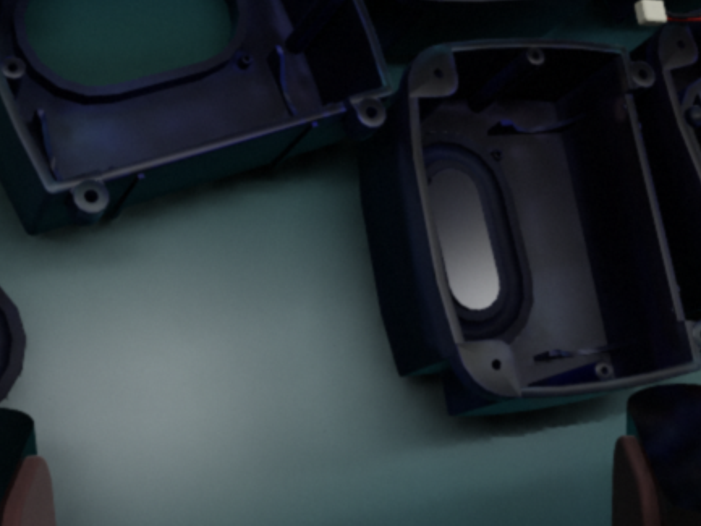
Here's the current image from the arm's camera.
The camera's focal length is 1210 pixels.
camera-to-spot at <564, 93> distance (inches) = 11.4
camera depth of the dark blue housing seen at <62, 148> (inches) = 9.7
the spot at <60, 34> depth (from camera) (inches) = 10.0
the dark blue housing seen at <62, 148>–the spot at <319, 411> distance (inches) = 3.0
the spot at <319, 411> z-depth (inches) = 10.0
spatial distance the spot at <522, 263> to the spot at <564, 93> (inches) = 1.8
the spot at <363, 266> z distance from camera (inches) = 10.5
camera depth of the spot at <522, 263> (inches) = 10.8
